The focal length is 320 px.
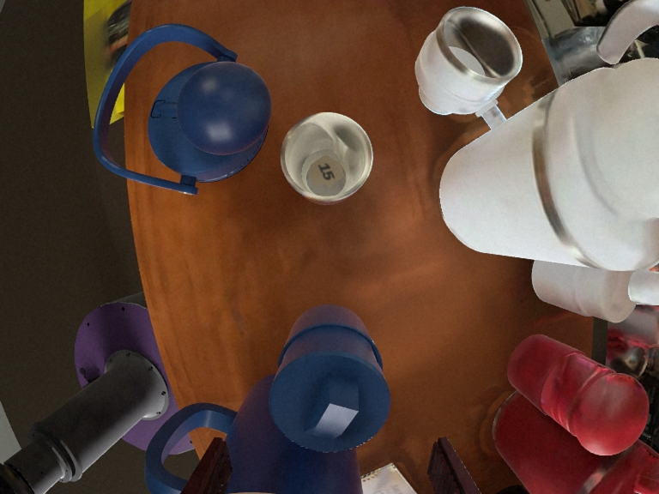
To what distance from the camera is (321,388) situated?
0.169 metres

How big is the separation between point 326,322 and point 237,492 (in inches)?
5.10

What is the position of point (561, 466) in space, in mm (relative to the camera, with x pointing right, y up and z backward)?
(225, -213, -198)

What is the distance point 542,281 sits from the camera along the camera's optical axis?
0.938 ft

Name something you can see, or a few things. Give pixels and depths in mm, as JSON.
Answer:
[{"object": "red container", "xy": [586, 401], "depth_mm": 180}, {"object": "white cup", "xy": [491, 53], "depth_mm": 203}, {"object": "small blue container", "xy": [316, 382], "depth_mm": 169}, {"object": "white thermos", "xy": [517, 221], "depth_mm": 184}]

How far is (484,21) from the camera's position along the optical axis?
0.180 metres

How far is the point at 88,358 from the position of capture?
821 millimetres

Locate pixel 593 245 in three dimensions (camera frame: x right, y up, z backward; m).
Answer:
(0.137, 0.001, -0.127)

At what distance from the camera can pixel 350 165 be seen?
0.296 meters

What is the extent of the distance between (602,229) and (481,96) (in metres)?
0.135

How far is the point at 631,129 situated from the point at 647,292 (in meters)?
0.088

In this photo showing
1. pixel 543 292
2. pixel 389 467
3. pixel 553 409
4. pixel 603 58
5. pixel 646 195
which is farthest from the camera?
pixel 389 467

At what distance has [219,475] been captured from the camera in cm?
10.4

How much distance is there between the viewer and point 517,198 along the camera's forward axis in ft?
0.570

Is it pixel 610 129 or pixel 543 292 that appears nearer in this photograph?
pixel 610 129

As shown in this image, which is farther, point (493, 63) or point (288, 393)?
point (493, 63)

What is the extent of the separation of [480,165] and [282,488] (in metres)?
0.257

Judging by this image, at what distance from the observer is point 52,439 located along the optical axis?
1.310ft
